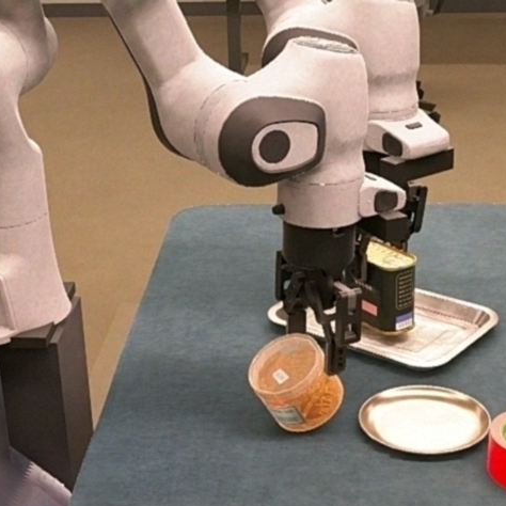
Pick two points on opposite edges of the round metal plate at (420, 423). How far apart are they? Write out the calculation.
Actual size ≈ 14.2 cm
Edges: (358, 420), (491, 420)
Size in pixels = 491 - 358 = 133 px
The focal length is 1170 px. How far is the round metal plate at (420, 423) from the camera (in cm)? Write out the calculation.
Depth = focal length · actual size / size in pixels = 1170 · 14.2 / 133 = 124.9 cm
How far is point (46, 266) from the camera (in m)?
1.492
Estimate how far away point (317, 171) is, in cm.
113.6
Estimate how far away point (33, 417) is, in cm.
153.5
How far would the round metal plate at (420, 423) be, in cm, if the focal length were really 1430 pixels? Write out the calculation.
Depth = focal length · actual size / size in pixels = 1430 · 14.2 / 133 = 152.7 cm
